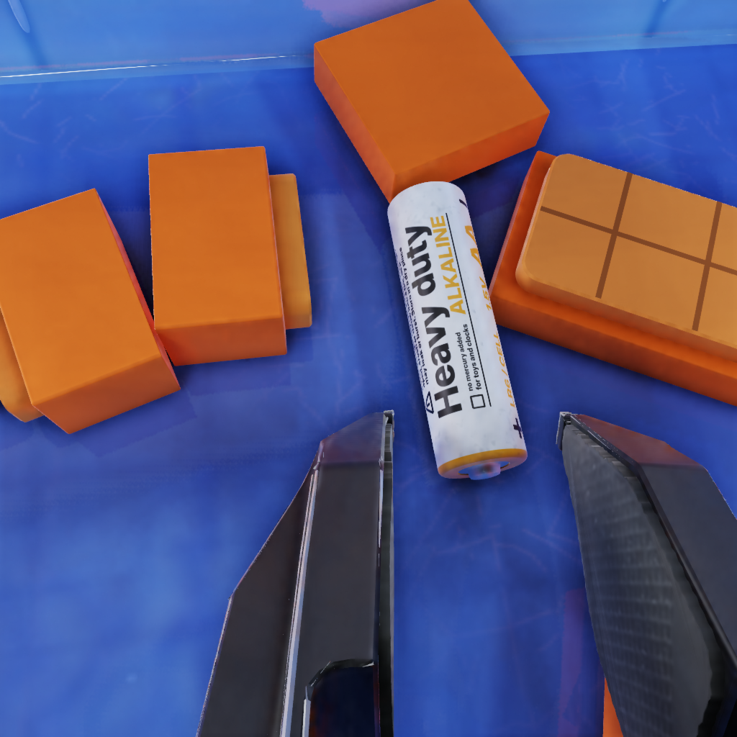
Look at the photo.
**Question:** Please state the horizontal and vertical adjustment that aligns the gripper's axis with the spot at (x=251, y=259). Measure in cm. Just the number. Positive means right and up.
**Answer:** (-3.3, 2.0)

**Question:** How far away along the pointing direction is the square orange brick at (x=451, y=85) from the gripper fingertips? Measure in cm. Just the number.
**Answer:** 4.8

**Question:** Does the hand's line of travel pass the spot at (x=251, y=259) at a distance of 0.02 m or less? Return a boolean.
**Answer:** False

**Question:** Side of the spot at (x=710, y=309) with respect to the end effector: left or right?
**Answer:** right

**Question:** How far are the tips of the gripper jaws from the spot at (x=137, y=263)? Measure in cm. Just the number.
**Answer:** 6.6

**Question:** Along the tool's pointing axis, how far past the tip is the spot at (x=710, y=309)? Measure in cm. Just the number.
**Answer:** 1.7

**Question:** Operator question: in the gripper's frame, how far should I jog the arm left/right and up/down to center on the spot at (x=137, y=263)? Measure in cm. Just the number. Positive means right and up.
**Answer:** (-5.7, 1.4)

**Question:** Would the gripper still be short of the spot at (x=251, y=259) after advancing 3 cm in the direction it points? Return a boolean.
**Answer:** False

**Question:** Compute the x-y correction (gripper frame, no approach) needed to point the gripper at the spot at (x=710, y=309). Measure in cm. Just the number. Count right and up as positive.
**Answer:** (4.0, 1.2)

